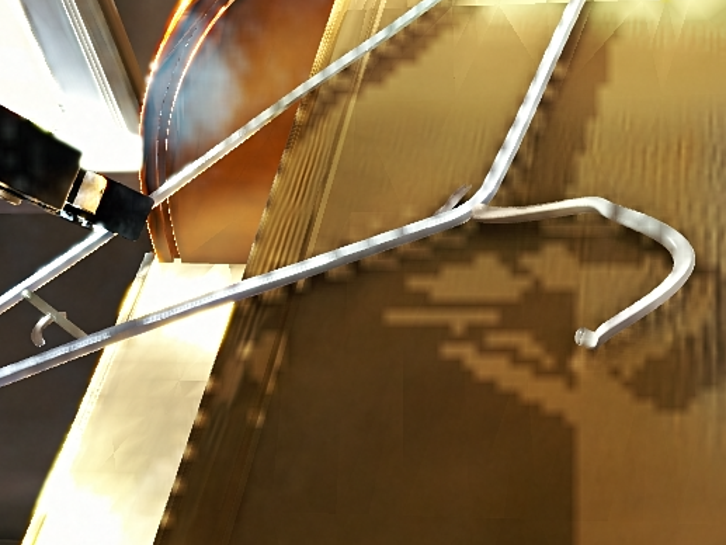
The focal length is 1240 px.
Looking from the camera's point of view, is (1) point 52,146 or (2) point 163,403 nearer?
(1) point 52,146

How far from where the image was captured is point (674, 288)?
1.556 ft

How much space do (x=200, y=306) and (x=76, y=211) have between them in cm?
7.3

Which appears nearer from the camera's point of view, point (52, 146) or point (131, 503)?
point (52, 146)

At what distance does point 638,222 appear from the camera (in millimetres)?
504

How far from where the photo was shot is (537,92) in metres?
0.578

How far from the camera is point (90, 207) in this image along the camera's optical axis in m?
0.541

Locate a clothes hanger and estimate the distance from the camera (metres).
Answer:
(218, 299), 0.524 metres

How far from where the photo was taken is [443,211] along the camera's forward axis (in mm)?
533

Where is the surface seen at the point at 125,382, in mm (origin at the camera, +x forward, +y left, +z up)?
(1102, 204, -96)

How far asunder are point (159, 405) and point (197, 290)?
0.446 feet

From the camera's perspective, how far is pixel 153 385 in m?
1.093

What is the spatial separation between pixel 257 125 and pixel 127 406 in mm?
533

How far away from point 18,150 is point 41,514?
58.3 centimetres

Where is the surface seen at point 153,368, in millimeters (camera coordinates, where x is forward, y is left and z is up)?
(1108, 181, -85)

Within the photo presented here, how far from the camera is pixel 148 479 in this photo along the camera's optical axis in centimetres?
102.0

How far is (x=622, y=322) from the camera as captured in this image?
0.467 meters
